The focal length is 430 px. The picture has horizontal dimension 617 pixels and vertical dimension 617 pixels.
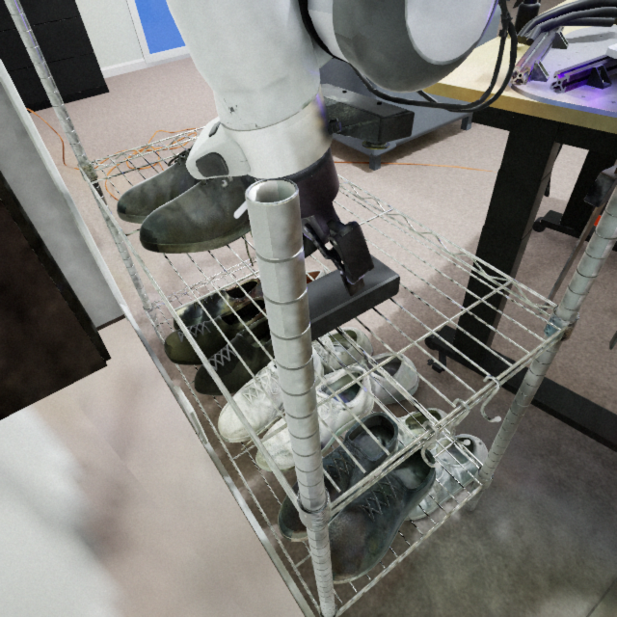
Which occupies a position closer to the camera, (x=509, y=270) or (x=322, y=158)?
(x=322, y=158)

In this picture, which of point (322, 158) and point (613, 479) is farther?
point (613, 479)

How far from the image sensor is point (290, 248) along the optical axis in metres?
0.183

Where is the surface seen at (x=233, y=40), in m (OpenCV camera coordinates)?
(-0.049, -0.175, 0.279)

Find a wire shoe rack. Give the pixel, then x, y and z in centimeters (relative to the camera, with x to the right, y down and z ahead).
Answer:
[284, 261], at (-1.0, -2.0, 18.7)

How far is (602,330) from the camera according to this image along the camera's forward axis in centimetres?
125.2

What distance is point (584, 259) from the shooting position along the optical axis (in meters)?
0.461

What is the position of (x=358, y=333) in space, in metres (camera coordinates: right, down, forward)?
(0.136, 0.067, 1.171)

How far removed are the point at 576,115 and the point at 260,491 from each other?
93.4 centimetres

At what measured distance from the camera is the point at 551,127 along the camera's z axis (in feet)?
2.272

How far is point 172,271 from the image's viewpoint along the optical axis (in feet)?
5.248

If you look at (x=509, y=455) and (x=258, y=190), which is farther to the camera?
(x=509, y=455)

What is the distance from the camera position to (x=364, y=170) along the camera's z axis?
81.32 inches

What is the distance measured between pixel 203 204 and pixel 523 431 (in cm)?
91.4

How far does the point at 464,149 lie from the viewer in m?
2.145

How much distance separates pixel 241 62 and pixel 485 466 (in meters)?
0.776

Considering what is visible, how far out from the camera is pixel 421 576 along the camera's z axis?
2.754ft

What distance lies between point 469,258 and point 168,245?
3.904 feet
